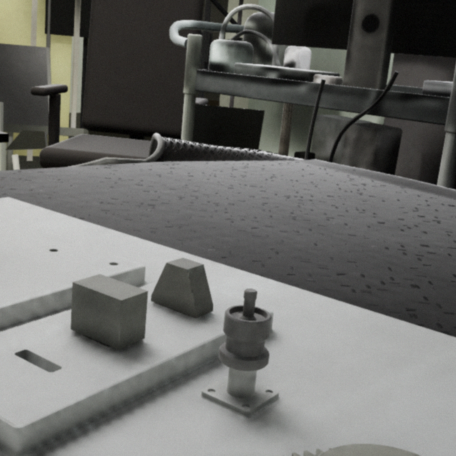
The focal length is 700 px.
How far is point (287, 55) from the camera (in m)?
1.575
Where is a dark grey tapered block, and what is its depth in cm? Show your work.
Pixel: (185, 279)
Endpoints: (159, 276), (210, 295)
Size in pixels = sqrt((210 - 159)^2 + (295 - 276)^2) = 54 px
Actual size ≈ 1.9 cm
Distance from the camera = focal length * actual size / size in pixels = 700 * 1.9 / 54 = 24.6 cm
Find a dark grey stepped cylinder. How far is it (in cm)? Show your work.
Pixel: (249, 348)
Endpoints: (243, 370), (247, 288)
Size in pixels = sqrt((247 - 243)^2 + (370 - 288)^2) = 82 px
Actual size ≈ 2.3 cm
Distance from the camera = focal length * actual size / size in pixels = 700 * 2.3 / 82 = 19.6 cm
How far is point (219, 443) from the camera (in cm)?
18.4
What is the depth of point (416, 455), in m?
0.147
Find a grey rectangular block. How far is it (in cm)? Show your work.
Pixel: (92, 303)
Endpoints: (71, 309), (145, 314)
Size in pixels = sqrt((145 - 71)^2 + (314 - 309)^2) = 74 px
Actual size ≈ 2.4 cm
Distance from the camera = focal length * actual size / size in pixels = 700 * 2.4 / 74 = 22.7 cm
